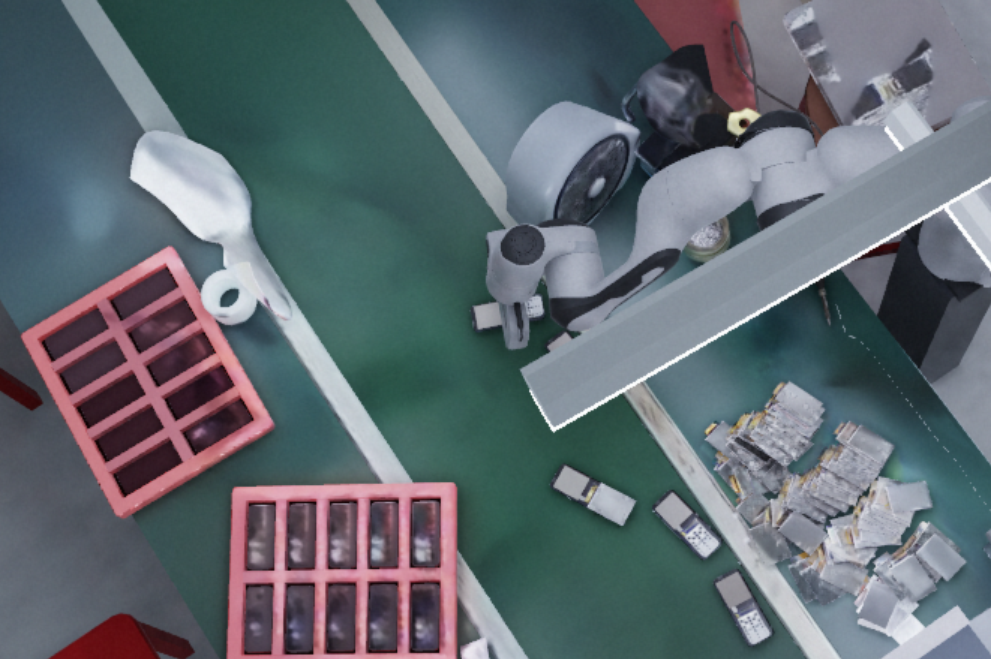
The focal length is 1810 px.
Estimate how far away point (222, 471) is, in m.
3.226
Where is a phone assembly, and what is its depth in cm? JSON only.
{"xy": [688, 521], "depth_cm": 310.9}
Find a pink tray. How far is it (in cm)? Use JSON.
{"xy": [96, 463], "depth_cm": 322.7}
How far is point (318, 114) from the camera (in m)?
3.364
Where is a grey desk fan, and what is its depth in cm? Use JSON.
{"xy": [582, 161], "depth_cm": 303.9}
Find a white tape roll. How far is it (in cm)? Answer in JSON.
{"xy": [216, 291], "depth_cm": 326.8}
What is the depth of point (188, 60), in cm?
341.8
